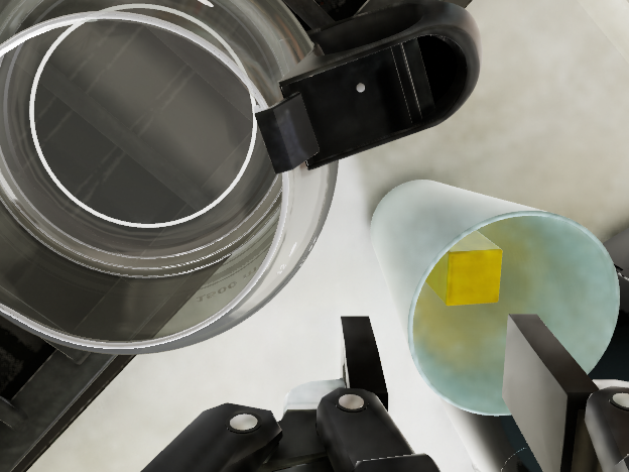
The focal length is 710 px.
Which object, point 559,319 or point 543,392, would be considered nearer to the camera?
point 543,392

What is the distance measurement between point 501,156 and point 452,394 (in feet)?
0.526

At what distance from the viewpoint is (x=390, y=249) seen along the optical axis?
333 millimetres

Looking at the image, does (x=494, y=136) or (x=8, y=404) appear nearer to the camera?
(x=8, y=404)

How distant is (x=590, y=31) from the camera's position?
1.276 ft

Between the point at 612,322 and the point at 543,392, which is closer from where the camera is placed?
the point at 543,392

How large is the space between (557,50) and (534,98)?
0.027m

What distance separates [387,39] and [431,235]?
105mm

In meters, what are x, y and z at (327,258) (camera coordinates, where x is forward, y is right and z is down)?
(0.402, 0.007, 0.013)

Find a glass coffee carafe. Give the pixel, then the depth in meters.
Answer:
[143, 174], 0.333 meters

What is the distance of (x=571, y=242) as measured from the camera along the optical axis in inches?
11.90

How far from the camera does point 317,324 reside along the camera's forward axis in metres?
0.414

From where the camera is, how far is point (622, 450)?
0.353 ft

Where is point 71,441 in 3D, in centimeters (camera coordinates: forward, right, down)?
(40.9, -14.2, 12.0)

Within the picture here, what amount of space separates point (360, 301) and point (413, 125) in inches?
8.32

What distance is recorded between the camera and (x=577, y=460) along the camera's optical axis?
0.132m

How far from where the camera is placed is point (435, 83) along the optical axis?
225 millimetres

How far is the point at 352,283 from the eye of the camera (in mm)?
410
